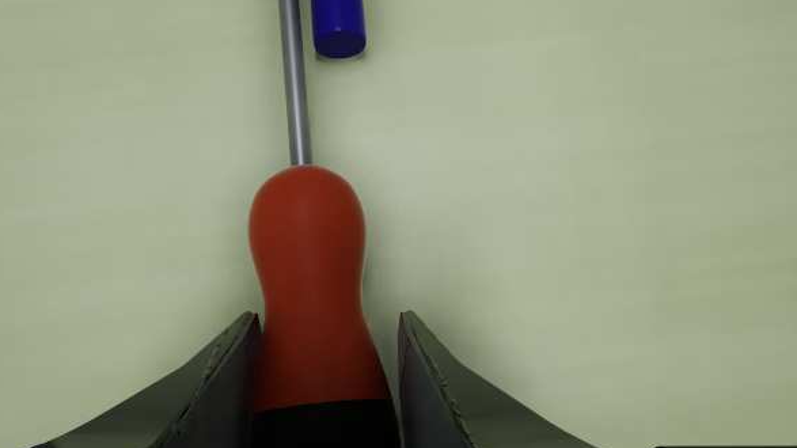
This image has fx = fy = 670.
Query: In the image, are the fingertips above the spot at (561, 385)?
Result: Yes.
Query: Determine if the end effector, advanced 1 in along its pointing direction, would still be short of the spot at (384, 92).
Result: yes
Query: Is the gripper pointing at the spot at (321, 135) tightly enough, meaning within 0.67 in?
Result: yes
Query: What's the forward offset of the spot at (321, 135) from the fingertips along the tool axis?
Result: The spot at (321, 135) is 1.9 in ahead.
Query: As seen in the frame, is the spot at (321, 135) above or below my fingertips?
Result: In the frame, the spot at (321, 135) is above the fingertips.
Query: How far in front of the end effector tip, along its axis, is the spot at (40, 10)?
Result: 3.3 in forward.
